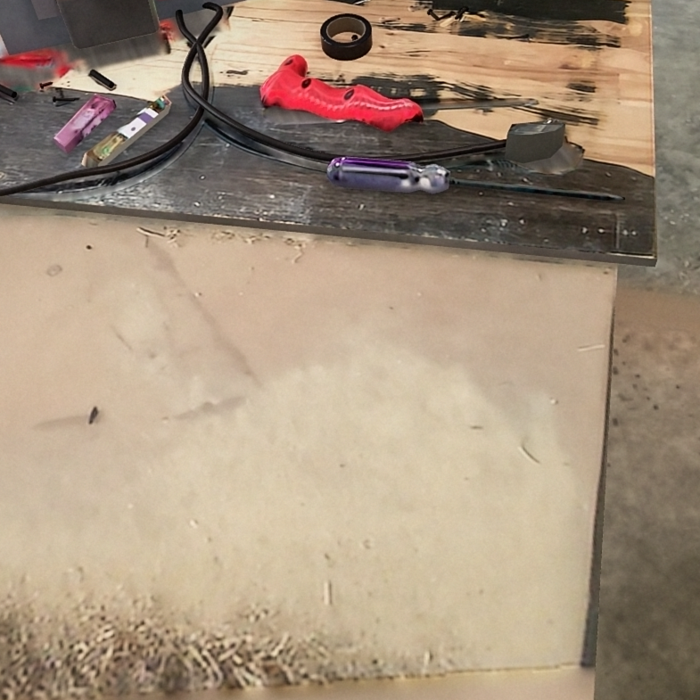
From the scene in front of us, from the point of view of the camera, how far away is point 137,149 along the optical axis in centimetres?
84.4

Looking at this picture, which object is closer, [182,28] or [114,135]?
[114,135]

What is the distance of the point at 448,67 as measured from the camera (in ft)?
2.890

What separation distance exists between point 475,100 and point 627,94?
13.4cm

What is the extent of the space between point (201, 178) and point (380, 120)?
0.528 ft

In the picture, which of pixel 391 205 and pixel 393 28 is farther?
pixel 393 28

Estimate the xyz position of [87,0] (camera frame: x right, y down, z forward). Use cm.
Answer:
(-23.1, -30.8, 85.3)

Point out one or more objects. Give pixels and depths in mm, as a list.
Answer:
- red curved handle [309,95]: 849 mm
- pink rectangular block [66,137]: 841 mm
- long thin multicoloured bar [135,130]: 844 mm
- purple handled screwdriver [405,177]: 781 mm
- black power cord [546,145]: 799 mm
- black tape roll [330,31]: 903 mm

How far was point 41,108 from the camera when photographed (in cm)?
87.9

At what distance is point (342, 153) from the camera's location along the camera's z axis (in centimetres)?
82.8

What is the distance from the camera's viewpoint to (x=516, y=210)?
78.3 centimetres

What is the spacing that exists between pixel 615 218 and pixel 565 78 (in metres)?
0.167

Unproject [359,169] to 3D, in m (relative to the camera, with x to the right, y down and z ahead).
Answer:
(0.008, -0.146, 0.784)

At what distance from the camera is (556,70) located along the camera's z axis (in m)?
0.871

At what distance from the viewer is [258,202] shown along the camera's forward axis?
0.803 metres

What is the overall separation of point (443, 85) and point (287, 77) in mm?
140

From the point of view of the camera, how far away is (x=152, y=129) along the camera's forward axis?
0.857 metres

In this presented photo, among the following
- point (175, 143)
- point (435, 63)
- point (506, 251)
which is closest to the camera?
point (506, 251)
